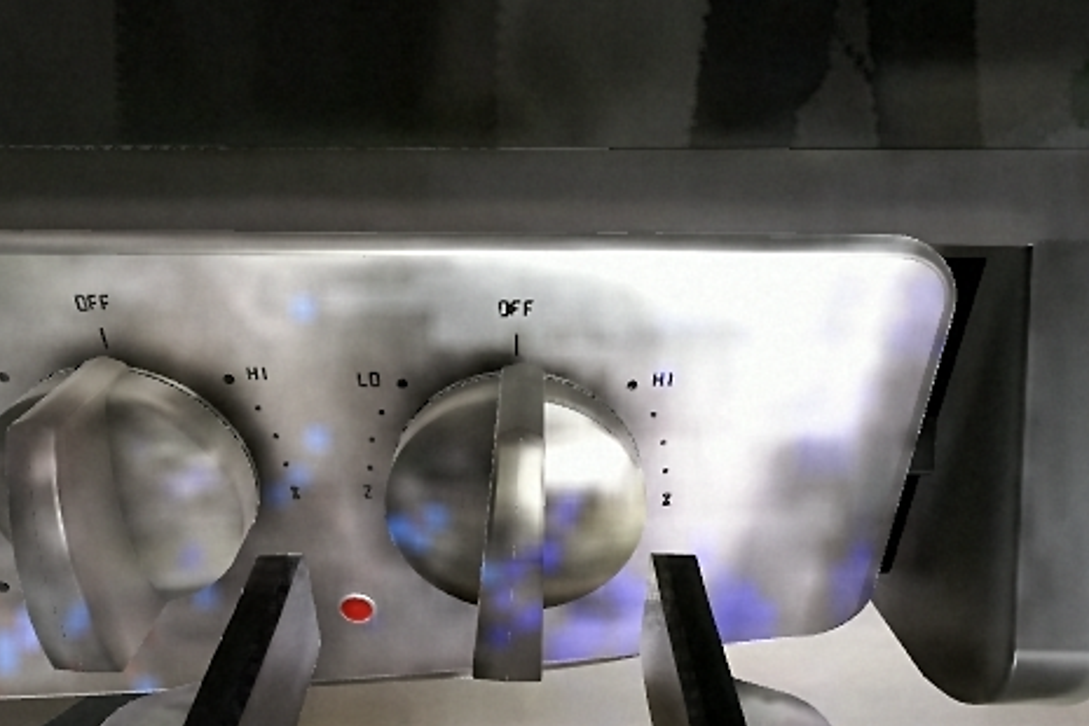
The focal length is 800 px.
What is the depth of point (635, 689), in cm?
109.2
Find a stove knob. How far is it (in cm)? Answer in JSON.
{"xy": [71, 474], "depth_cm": 13.3}
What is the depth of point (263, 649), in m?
0.110
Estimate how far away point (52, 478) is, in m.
0.129
